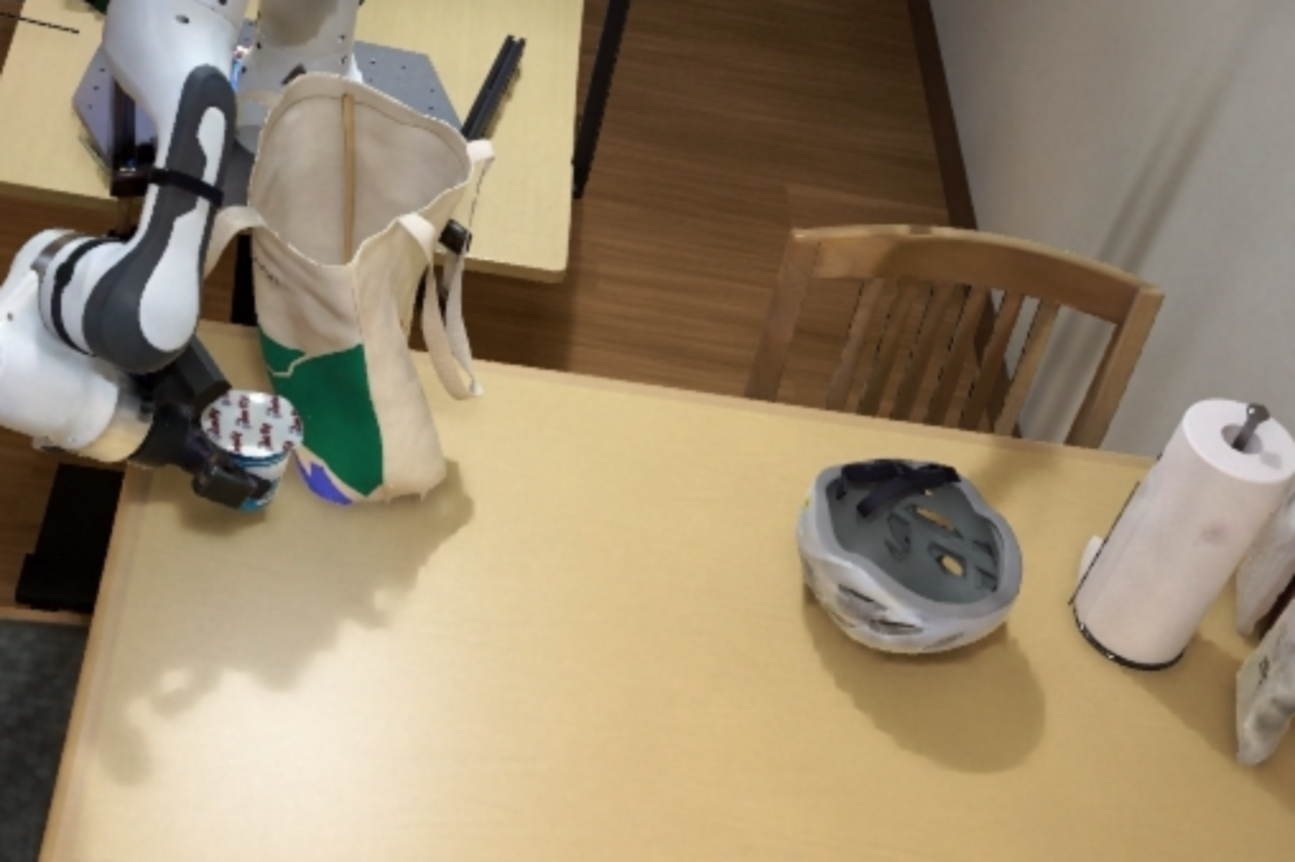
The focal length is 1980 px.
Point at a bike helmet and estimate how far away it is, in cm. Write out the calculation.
Position in the image: (862, 547)
Endpoints: (800, 555), (1022, 555)
Size in the image = 1022 - 800 = 222 px
Actual size ≈ 22.3 cm
Distance from the camera = focal length · actual size / size in the image = 1980 · 22.3 / 222 = 198.9 cm
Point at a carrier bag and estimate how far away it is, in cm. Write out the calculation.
Position in the image: (335, 233)
Endpoints: (336, 502), (354, 81)
Size in the image = √((354 - 336)² + (502 - 81)²) = 421 px
Actual size ≈ 43.0 cm
Distance from the camera = focal length · actual size / size in the image = 1980 · 43.0 / 421 = 202.2 cm
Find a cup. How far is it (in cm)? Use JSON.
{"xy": [245, 414], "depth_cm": 188.9}
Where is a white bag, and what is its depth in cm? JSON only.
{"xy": [1263, 569], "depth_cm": 213.8}
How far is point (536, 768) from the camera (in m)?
1.869
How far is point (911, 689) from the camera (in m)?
2.027
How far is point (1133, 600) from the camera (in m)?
2.055
